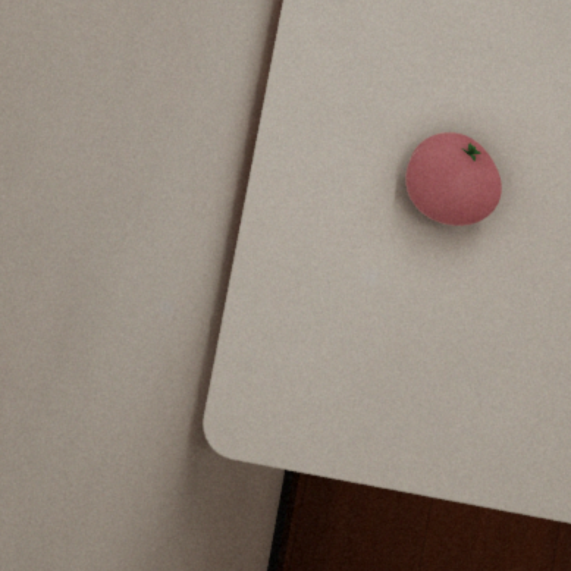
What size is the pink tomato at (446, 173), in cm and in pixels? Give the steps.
Physical size ~ 7.1 cm
Edge pixels: (417, 145), (488, 215)
Apparent size = sqrt((488 - 417)**2 + (215 - 145)**2) = 100 px
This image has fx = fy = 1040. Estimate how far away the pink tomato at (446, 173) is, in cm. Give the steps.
Depth = focal length * physical size / apparent size = 1040 * 7.1 / 100 = 73.8 cm
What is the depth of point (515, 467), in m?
0.725
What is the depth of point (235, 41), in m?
0.724
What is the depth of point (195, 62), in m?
0.631
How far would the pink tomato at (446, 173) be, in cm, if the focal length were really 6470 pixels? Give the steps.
Depth = focal length * physical size / apparent size = 6470 * 7.1 / 100 = 459.4 cm
